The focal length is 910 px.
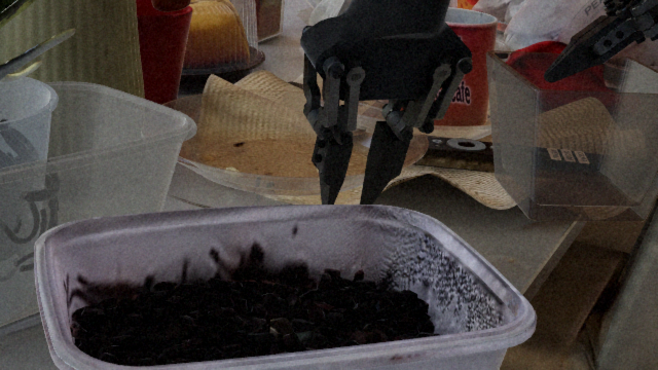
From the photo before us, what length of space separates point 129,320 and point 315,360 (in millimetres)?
120

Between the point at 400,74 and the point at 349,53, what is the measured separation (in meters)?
0.036

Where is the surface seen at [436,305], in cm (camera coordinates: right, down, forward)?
(5.4, 6.0, 45.7)

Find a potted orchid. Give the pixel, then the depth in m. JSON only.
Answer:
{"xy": [26, 56], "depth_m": 0.460}

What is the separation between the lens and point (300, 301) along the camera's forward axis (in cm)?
45.2

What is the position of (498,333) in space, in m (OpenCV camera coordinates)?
(0.068, 0.059, 0.365)

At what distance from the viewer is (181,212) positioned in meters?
0.451

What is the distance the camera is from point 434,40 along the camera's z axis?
1.582 ft

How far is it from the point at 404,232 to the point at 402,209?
1.2 centimetres

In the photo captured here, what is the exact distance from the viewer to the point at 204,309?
42.8 cm

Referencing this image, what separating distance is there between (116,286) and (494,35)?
1.618 ft

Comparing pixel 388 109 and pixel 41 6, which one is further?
pixel 41 6

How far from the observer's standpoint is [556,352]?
1.099 m

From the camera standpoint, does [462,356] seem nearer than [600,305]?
Yes

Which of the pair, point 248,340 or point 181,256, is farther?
point 181,256

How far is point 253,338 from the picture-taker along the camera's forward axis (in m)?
0.412

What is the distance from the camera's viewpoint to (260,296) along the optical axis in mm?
455

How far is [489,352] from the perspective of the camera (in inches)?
14.63
